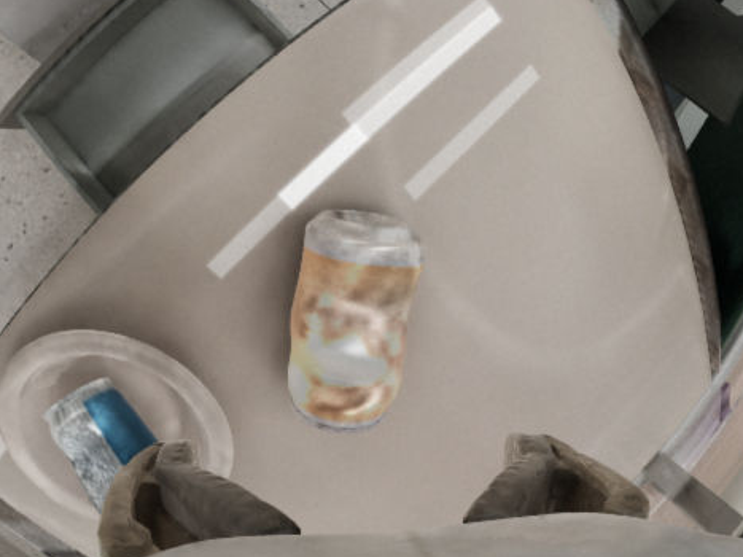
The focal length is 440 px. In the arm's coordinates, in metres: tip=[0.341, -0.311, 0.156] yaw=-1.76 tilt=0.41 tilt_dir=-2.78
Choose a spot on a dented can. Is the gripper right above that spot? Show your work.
Dented can: at (365, 339)
Spot straight below the gripper: (311, 360)
Gap right in the picture ~ 0.025 m
Gap up in the picture ~ 0.015 m
Picture right, in the arm's axes = (cos(yaw), sin(yaw)) = (cos(-1.76), sin(-1.76)) = (-0.188, -0.982)
Picture up, in the arm's axes = (-sin(yaw), cos(yaw)) = (0.982, -0.188)
Move = gap right * picture right + gap up * picture up = 0.025 * (-0.188, -0.982) + 0.015 * (0.982, -0.188) = (0.010, -0.027) m
Target = tip + move = (0.341, -0.311) + (0.010, -0.027) = (0.351, -0.338) m
Distance to move = sqrt(0.010**2 + (-0.027)**2) = 0.029 m
Lined up (within 0.02 m)? 0.029 >= 0.02, so no
